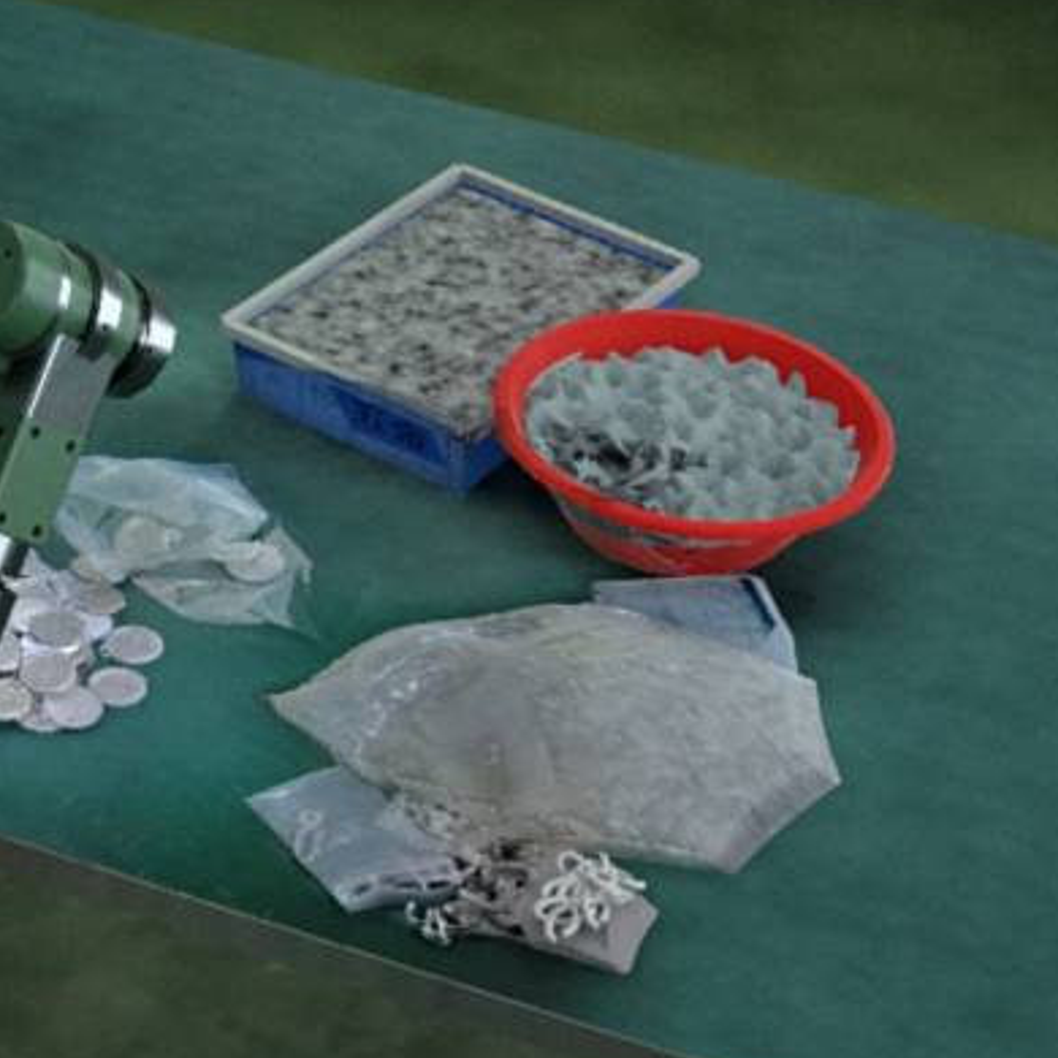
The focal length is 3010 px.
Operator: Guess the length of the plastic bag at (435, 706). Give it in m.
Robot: about 0.34 metres
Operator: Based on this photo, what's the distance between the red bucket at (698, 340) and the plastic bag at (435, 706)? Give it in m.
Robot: about 0.48 metres
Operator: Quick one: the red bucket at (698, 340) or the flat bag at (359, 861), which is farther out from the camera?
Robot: the red bucket
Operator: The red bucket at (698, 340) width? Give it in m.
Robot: about 0.29 metres
